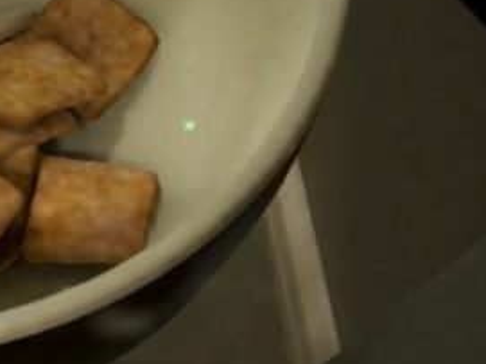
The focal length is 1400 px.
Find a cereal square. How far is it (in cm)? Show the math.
Pixel: (117, 226)
Edge pixels: (30, 205), (150, 225)
Span in the image = sqrt((150 - 30)**2 + (225 - 205)**2) = 122 px
Real span ~ 1.8 cm
Distance from the camera = focal length * real span / span in the image = 1400 * 1.8 / 122 = 20.7 cm
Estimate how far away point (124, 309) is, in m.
0.155
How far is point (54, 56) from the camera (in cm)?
22.2
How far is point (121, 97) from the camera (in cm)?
22.6
